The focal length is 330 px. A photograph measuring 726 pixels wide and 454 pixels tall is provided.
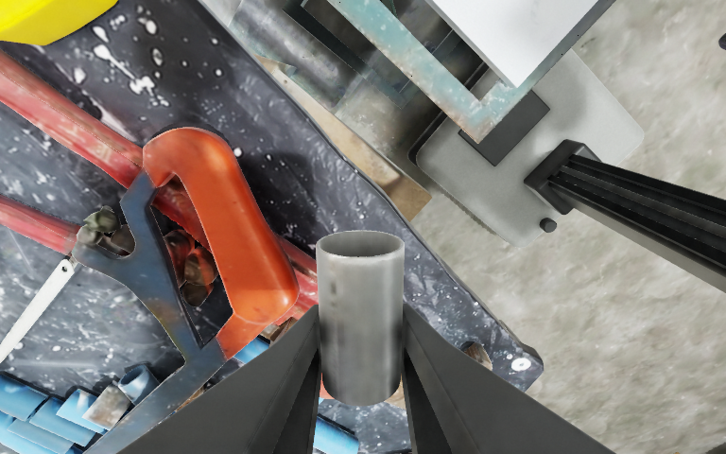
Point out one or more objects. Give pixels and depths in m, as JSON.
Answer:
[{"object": "orange handled hacksaw", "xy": [215, 173], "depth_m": 0.174}, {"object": "large red pipe wrench", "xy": [53, 106], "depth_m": 0.179}, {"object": "white saw blade", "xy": [20, 329], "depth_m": 0.229}]

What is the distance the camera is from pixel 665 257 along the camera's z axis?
1.958 feet

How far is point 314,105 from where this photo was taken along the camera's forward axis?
2.680 ft

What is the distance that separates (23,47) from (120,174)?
3.26 inches

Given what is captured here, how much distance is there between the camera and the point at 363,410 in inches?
11.58

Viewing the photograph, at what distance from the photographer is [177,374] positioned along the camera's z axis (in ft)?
0.761

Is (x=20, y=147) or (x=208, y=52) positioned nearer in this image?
(x=208, y=52)

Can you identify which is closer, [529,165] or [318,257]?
[318,257]

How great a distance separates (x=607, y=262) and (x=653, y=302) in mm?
307

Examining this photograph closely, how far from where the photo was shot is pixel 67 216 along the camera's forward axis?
0.221 metres

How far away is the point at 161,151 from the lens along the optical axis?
17.2 centimetres

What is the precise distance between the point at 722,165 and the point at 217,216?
5.351 feet

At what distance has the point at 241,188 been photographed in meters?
0.179

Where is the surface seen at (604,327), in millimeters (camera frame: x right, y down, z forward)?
(1030, 429, 1395)

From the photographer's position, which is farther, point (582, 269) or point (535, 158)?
point (582, 269)

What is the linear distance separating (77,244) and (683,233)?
2.459 feet

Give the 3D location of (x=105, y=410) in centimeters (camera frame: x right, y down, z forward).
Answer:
(-20.2, 14.3, 25.6)

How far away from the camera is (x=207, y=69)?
18.6 cm
